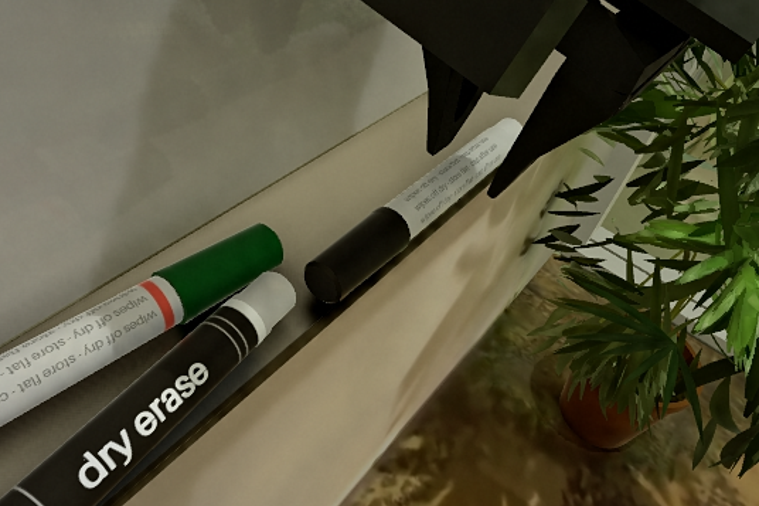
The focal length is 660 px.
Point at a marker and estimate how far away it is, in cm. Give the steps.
Location: (436, 192)
Edges: (447, 158), (470, 188)
Size in pixels = sqrt((470 - 447)**2 + (188 - 158)**2) = 38 px
True size ~ 1.5 cm
Depth = focal length * true size / size in pixels = 660 * 1.5 / 38 = 26.1 cm
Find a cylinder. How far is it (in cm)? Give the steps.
Location: (319, 278)
Edges: (342, 236), (372, 274)
Size in pixels = sqrt((372 - 342)**2 + (274 - 236)**2) = 48 px
True size ~ 1.6 cm
Depth = focal length * true size / size in pixels = 660 * 1.6 / 48 = 22.0 cm
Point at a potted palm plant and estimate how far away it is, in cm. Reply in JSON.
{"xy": [626, 350], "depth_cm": 67.3}
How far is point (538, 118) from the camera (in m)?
0.199
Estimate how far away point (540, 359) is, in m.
1.316
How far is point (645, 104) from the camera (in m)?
0.845
